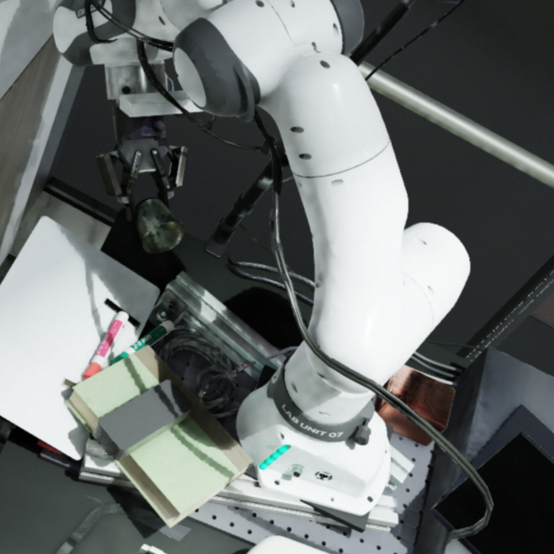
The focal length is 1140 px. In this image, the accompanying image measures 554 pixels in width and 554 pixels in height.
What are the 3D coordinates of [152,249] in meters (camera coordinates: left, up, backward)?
(0.185, 0.041, -1.690)

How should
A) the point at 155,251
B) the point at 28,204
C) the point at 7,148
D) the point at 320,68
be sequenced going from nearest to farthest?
1. the point at 320,68
2. the point at 155,251
3. the point at 7,148
4. the point at 28,204

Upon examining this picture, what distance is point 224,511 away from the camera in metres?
1.50

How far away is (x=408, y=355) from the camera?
1.25 metres

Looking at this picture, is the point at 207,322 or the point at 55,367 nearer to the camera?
the point at 55,367

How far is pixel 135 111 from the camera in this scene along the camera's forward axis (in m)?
1.57

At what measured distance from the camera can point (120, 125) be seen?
165.4cm

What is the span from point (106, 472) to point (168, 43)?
548 millimetres

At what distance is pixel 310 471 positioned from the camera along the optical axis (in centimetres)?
149.1

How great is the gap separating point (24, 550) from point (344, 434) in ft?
1.38

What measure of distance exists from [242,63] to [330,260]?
0.23 meters

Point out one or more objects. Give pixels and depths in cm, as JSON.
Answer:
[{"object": "dark grey cable coil", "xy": [196, 341], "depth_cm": 160.9}]

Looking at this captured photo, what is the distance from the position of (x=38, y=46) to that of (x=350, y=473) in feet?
2.80

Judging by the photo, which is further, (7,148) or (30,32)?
(7,148)

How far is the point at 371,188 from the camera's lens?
3.878 feet

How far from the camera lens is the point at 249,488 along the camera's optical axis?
1489 millimetres

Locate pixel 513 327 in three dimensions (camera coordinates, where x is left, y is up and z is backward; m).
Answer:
(-0.529, -0.113, -2.560)

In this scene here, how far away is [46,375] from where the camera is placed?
147.4 centimetres
